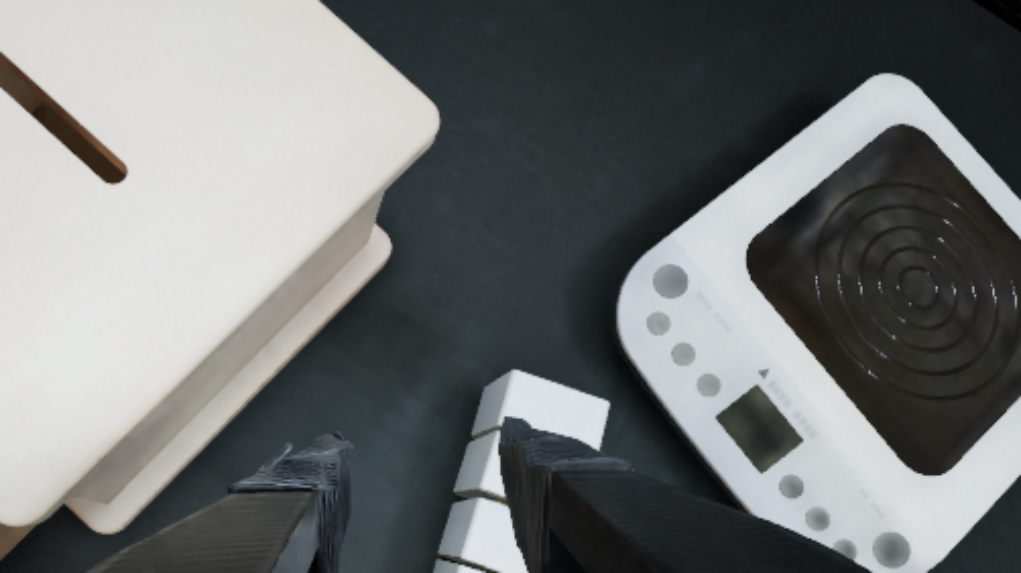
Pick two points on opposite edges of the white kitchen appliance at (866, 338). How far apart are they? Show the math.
Physical size ≈ 15.4 cm
Edge pixels: (731, 186), (1004, 493)
Size in pixels = √((1004 - 731)² + (493 - 186)²) = 411 px
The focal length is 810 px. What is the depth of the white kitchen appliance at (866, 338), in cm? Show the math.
Depth = focal length × physical size / size in pixels = 810 × 15.4 / 411 = 30.4 cm
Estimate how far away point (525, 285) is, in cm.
33.2
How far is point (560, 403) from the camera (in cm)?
28.2
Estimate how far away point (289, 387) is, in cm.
30.6
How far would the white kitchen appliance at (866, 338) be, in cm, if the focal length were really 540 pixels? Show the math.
Depth = focal length × physical size / size in pixels = 540 × 15.4 / 411 = 20.2 cm
